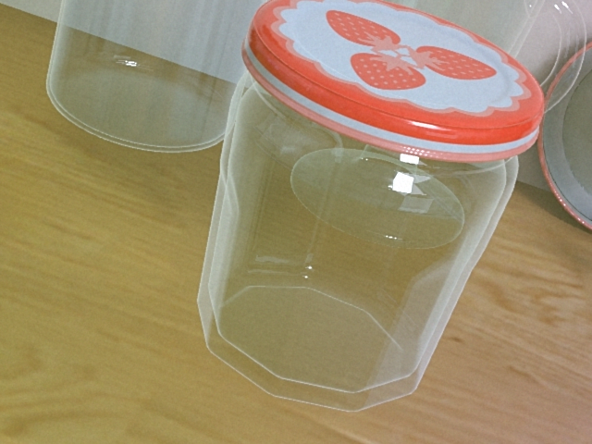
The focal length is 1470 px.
> distance the point at (14, 307) and the point at (396, 72)
(in cm)
12.5 cm
> Is the point at (396, 72) or the point at (518, 243) the nearer one?
The point at (396, 72)
> what's the real distance the point at (487, 400) to the point at (518, 243)
(in cm)
10.7 cm
> Distance between the point at (343, 420) and the point at (108, 408) please
(in cm)
6.6 cm
> Need depth of the point at (585, 5) from the camera. (in cm)
53.9 cm
> What depth does the camera see the point at (14, 307) at? (in cm)
41.0 cm
> Range to the point at (343, 420)? (in cm)
40.4 cm
> Along the viewing direction, how far away is the point at (487, 400)? (in cm)
43.2 cm
